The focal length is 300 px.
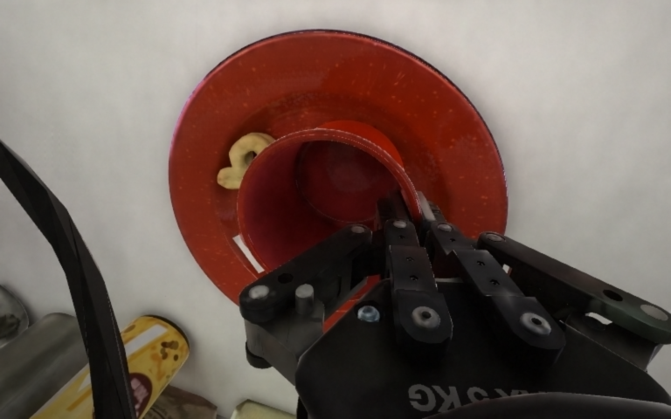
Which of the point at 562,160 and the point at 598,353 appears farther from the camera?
the point at 562,160

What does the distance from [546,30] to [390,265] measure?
179mm

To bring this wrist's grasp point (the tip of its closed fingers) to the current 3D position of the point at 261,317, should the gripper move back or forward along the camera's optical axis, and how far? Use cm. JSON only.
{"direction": "back", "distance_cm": 8.8}

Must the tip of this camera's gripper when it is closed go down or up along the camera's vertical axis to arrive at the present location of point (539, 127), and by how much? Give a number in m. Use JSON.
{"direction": "up", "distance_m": 0.052}

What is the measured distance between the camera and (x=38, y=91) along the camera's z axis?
0.260 m

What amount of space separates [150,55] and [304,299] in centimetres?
23.8

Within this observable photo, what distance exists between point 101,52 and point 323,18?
17.8 centimetres

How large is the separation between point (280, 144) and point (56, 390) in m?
0.434

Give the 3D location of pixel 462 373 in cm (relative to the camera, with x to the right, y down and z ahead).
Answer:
(2.9, 3.7, 6.8)

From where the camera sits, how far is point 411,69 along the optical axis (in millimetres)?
178

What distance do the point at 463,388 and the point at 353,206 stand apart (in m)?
0.166

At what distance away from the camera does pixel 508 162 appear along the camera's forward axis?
20.9cm

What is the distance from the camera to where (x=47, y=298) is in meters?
0.388

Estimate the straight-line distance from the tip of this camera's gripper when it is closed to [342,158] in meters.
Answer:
0.063

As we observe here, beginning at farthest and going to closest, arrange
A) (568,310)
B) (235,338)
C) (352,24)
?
(235,338) > (352,24) > (568,310)

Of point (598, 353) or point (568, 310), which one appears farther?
point (568, 310)

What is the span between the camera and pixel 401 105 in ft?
0.628

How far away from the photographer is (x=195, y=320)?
0.347 meters

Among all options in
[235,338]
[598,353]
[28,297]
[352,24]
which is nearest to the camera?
[598,353]

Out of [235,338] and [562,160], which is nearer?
[562,160]

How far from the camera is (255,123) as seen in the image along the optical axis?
224 millimetres

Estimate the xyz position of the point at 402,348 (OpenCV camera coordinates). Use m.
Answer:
(0.016, 0.033, 0.071)

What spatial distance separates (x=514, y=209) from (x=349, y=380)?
204 mm

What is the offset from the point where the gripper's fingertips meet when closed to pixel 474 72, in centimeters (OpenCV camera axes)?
(5.1, -8.6, 2.0)

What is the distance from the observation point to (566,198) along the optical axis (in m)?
0.211

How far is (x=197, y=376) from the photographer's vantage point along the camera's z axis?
0.394 meters

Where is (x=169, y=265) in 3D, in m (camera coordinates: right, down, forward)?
(-0.174, 0.059, 0.318)
